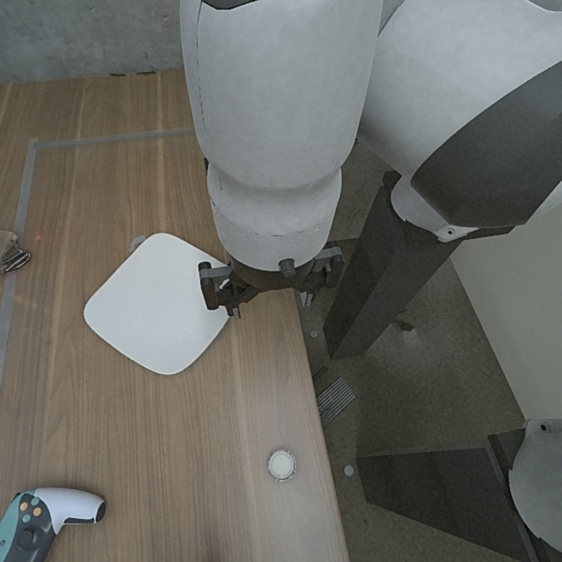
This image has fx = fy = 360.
how much farther is the white square plate seen at [150, 291] compared to the round lid seen at [281, 471]
=> About 0.112 m.
From where the camera sits, does the spot at pixel [377, 502] lie nearer than the spot at pixel [213, 262]? Reply YES or NO.
=> NO.
From the viewpoint of this shot, is the rectangular block seen at [6, 250] under 0.3 m away? Reply YES or NO.
=> NO.
what depth is the spot at pixel [138, 445] at
=> About 0.504 m.
